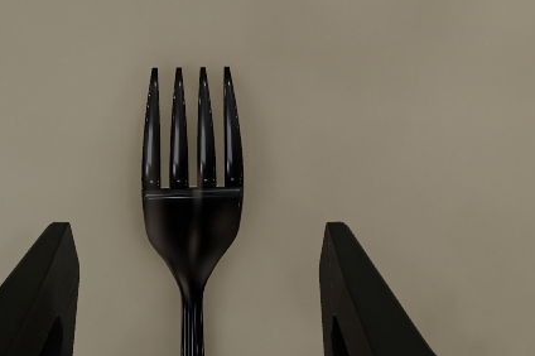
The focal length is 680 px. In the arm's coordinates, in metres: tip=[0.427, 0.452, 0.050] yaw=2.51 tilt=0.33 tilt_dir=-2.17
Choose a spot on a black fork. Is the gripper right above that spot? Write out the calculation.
Black fork: at (207, 225)
Where the gripper would land: (204, 148)
Offset right in the picture ≈ 0.001 m
Offset up in the picture ≈ -0.020 m
Picture right, in the arm's axes = (cos(yaw), sin(yaw)) = (cos(2.51), sin(2.51)) = (-0.807, 0.590)
Picture up, in the arm's axes = (-sin(yaw), cos(yaw)) = (-0.590, -0.807)
Move = offset right × picture right + offset up × picture up = 0.001 × (-0.807, 0.590) + (-0.020) × (-0.590, -0.807) = (0.011, 0.017) m
Goal = tip + move = (0.427, 0.452) + (0.011, 0.017) = (0.438, 0.469) m
Distance to move = √(0.011² + 0.017²) = 0.02025 m
Lined up (within 0.02 m)? 0.02025 ≥ 0.02, so no
